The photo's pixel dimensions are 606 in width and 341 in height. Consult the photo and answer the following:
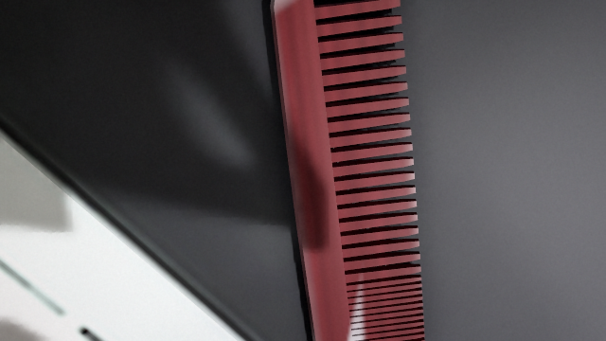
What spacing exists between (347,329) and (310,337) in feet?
0.034

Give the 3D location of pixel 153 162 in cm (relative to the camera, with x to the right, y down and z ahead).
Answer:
(-2.9, -0.2, 13.1)

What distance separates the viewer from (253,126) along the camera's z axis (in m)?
0.128

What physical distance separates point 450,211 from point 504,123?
21 mm

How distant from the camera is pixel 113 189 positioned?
5.26 inches

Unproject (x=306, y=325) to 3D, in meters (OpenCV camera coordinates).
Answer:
(0.001, 0.034, 0.147)

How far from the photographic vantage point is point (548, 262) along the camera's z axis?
14.1 centimetres

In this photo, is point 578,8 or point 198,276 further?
point 198,276

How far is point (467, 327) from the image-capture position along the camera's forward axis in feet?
0.485

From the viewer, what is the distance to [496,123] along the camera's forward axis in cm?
12.9

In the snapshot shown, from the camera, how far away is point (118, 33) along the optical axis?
0.121 metres

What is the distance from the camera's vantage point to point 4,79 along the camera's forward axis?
12.4 centimetres

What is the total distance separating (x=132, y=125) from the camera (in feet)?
0.421

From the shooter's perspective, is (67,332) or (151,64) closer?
(151,64)

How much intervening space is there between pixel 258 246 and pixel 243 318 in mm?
18

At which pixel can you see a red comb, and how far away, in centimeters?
[340,301], 14.0 centimeters

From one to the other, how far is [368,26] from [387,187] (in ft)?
0.104
